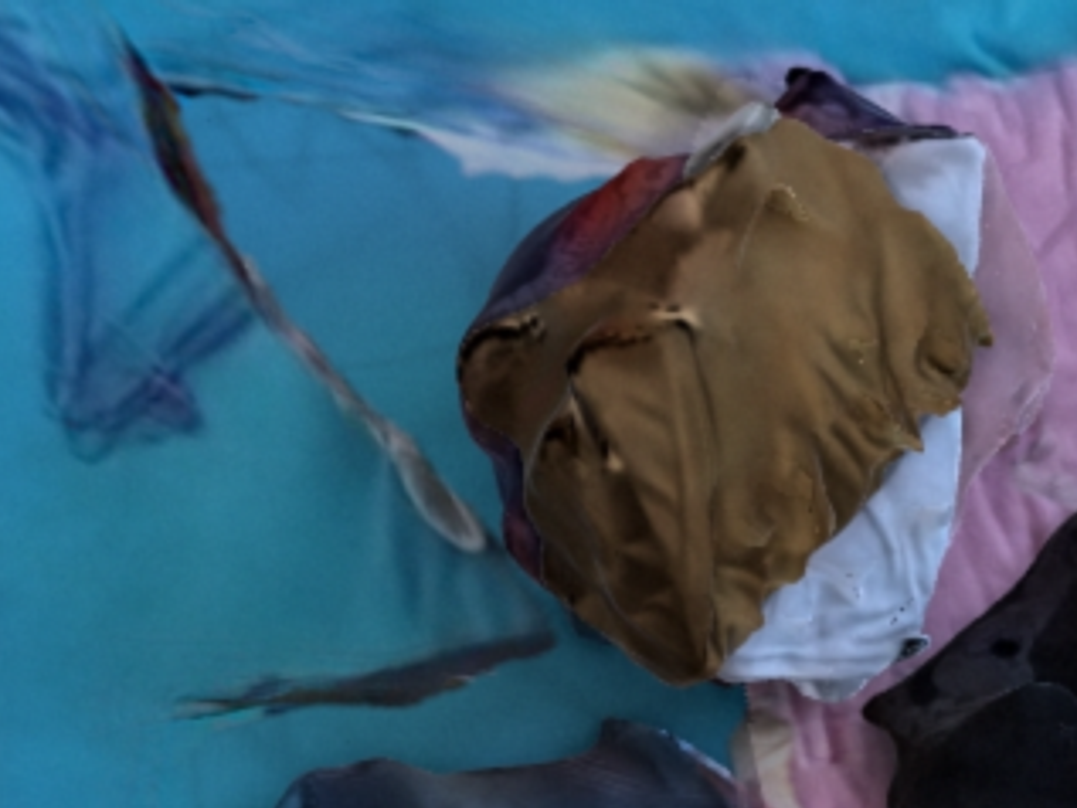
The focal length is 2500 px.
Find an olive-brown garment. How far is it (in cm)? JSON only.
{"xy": [715, 446], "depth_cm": 130.6}
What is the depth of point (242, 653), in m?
1.466
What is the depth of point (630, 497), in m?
1.302
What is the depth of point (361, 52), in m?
1.679
